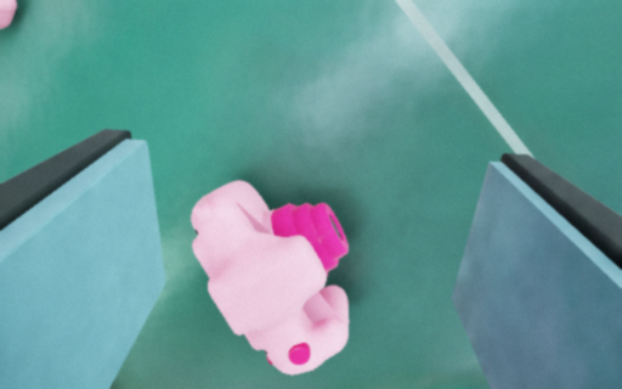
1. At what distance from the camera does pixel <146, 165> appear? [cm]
6 cm
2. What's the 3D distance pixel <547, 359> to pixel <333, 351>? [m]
0.11 m
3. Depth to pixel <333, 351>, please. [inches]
6 in
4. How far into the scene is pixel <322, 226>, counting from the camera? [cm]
15 cm
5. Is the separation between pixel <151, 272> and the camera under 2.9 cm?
No
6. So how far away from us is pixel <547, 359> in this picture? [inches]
2 in
